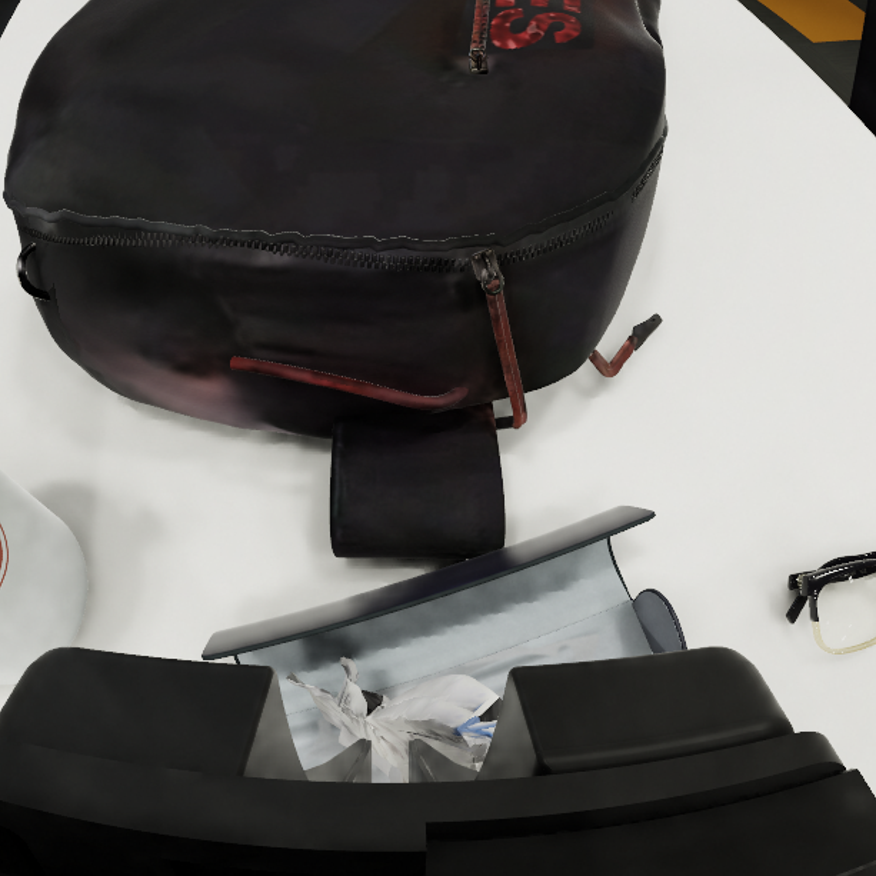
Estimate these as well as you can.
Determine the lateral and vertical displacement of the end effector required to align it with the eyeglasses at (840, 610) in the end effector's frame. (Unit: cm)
right: 19 centimeters / down: 4 centimeters
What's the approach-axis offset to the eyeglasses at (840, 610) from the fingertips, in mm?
82 millimeters
